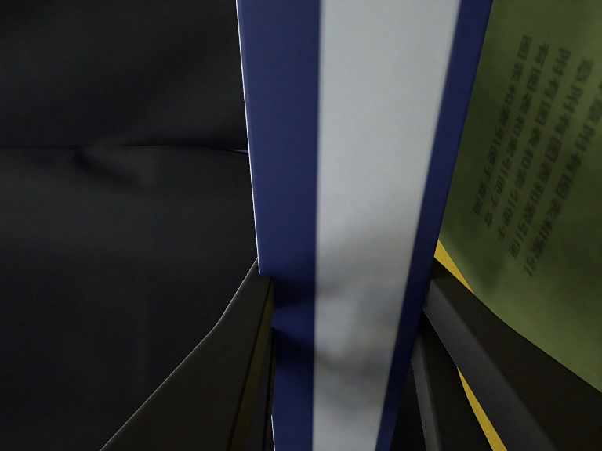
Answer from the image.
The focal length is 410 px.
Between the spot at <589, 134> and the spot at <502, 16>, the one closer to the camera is the spot at <589, 134>.
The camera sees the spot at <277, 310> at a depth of 0.093 m.
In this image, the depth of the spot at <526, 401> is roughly 0.055 m.
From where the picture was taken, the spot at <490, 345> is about 0.066 m away.
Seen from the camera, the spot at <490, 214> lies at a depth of 0.188 m.
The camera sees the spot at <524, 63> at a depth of 0.158 m.
